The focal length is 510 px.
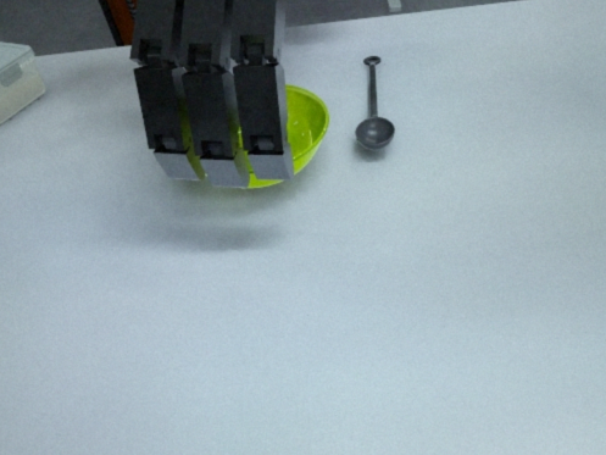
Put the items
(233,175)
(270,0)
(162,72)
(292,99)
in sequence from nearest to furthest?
(270,0) → (162,72) → (233,175) → (292,99)

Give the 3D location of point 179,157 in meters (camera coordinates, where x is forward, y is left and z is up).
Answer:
(0.411, 0.097, 0.056)

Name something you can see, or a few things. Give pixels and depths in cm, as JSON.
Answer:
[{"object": "black spoon", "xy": [376, 133], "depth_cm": 53.8}]

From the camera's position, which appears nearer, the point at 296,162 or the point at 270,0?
the point at 270,0

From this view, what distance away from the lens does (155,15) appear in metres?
0.373

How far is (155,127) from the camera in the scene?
1.308ft

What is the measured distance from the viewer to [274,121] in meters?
0.373

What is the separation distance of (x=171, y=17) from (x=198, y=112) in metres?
0.069

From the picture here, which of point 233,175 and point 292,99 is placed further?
point 292,99

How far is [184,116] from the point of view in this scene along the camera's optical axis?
0.396m

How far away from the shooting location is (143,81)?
383 millimetres

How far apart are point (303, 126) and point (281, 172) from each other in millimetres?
151

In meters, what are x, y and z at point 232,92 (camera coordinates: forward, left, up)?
(0.383, 0.053, 0.101)

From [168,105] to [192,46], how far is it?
0.047 metres

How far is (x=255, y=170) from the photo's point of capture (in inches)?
16.08

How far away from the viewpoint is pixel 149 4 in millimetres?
375

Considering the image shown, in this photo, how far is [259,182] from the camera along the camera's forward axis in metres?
0.471
